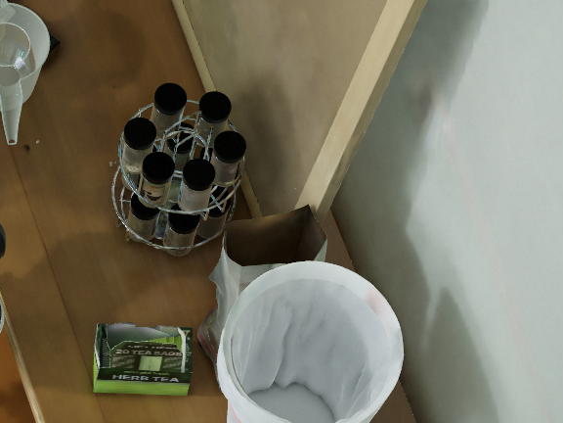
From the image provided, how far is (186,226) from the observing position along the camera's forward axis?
4.124m

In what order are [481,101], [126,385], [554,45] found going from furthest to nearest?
1. [126,385]
2. [481,101]
3. [554,45]

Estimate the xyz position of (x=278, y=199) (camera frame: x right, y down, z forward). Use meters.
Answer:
(-0.005, -0.017, 4.133)

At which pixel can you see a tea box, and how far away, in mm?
[112, 366], 4037 mm

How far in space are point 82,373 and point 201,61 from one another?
1.680 feet

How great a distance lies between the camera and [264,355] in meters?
4.050

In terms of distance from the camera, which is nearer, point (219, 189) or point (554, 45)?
point (554, 45)

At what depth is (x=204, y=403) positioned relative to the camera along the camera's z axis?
13.541 ft

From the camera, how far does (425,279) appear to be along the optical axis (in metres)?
4.051

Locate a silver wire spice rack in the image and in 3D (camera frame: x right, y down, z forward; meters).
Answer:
[163,219], at (-0.169, 0.012, 4.228)

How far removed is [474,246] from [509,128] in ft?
0.931

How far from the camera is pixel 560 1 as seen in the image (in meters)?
3.303

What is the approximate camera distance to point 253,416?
149.92 inches

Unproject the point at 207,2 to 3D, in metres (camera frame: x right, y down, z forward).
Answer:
(-0.106, -0.299, 4.233)

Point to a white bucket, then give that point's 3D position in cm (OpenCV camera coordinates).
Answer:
(306,315), at (3.4, 14.0, 397.9)

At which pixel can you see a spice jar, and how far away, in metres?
[225,145], 4.039 metres

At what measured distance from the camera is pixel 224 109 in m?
4.063

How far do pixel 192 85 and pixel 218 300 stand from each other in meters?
0.399

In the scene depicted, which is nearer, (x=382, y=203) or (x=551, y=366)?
(x=551, y=366)

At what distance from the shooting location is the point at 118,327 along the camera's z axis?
160.90 inches

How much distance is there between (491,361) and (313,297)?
0.255m
